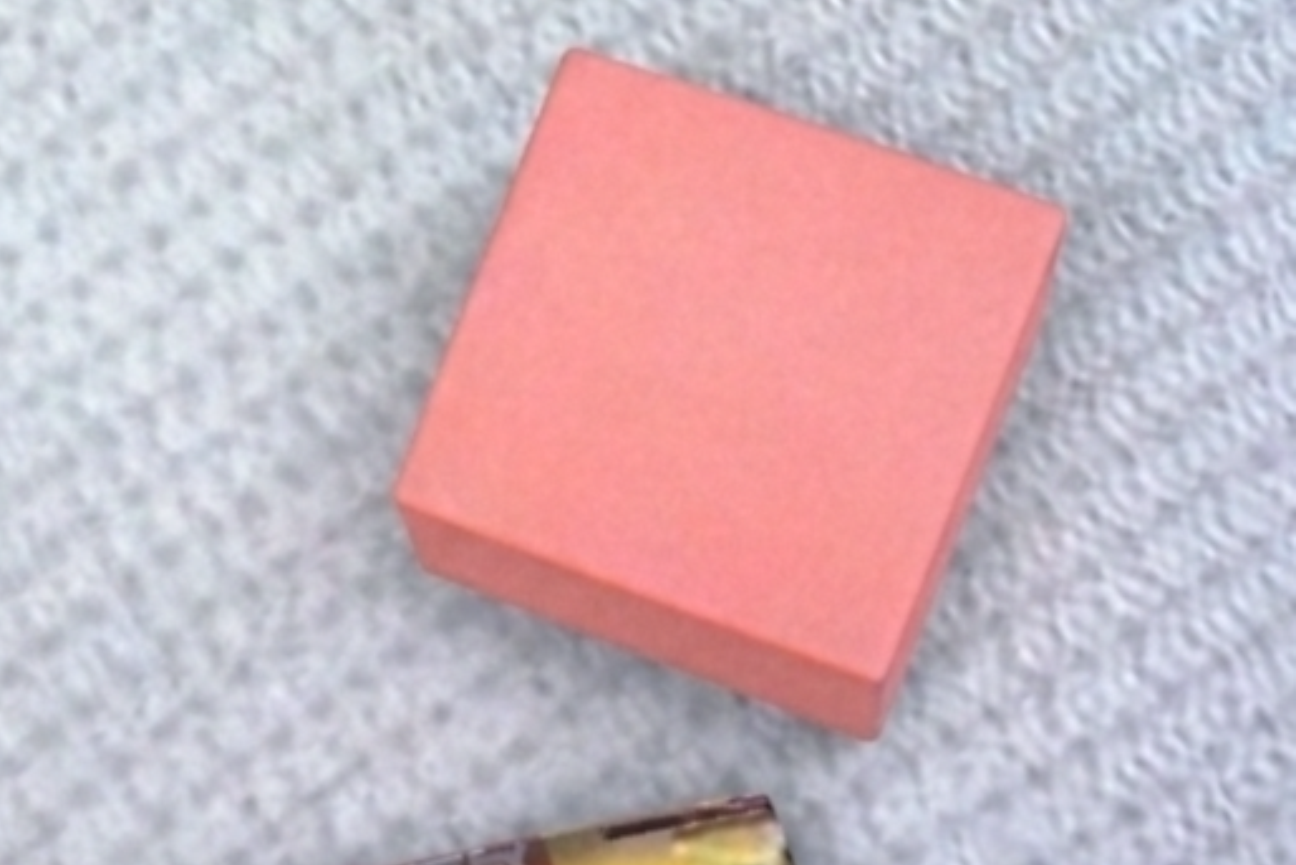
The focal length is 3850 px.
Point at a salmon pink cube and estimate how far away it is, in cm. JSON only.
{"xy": [694, 450], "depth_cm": 53.2}
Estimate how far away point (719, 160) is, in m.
0.54
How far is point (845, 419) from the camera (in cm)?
53.0
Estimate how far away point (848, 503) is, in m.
0.53
